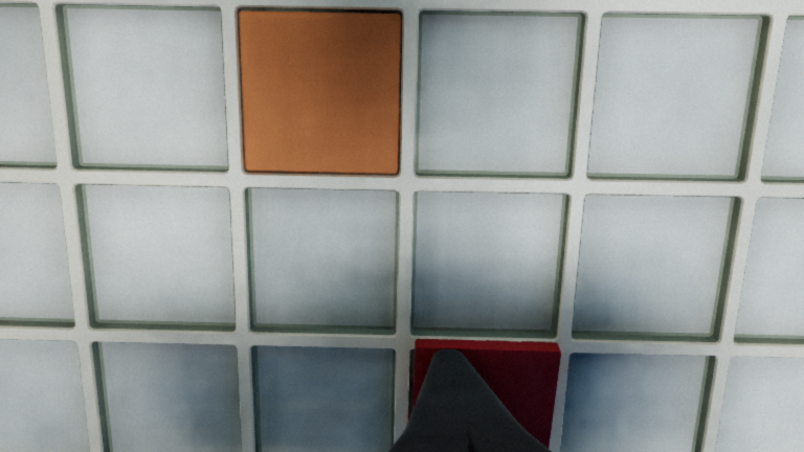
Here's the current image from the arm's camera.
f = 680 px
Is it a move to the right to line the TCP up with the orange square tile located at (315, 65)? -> No
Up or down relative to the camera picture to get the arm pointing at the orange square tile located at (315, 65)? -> Up
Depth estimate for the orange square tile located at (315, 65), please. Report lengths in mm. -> Around 111 mm
